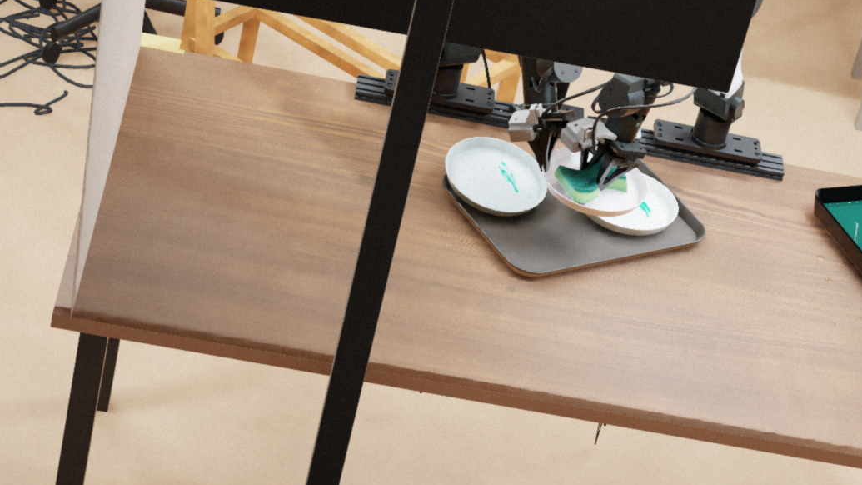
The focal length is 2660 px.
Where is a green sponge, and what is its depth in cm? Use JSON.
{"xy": [577, 186], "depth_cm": 443.4}
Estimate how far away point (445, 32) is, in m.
3.671
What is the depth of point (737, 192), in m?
4.793
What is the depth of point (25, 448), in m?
4.953
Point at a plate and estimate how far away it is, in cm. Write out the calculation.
Pixel: (474, 171)
Edge pixels: (445, 160), (546, 193)
Span in pixels = √((546 − 445)² + (193 − 160)²) = 106 px
Physical span ≈ 18.4 cm
Depth = focal length × physical span ÷ span in pixels = 2660 × 18.4 ÷ 106 = 461.7 cm
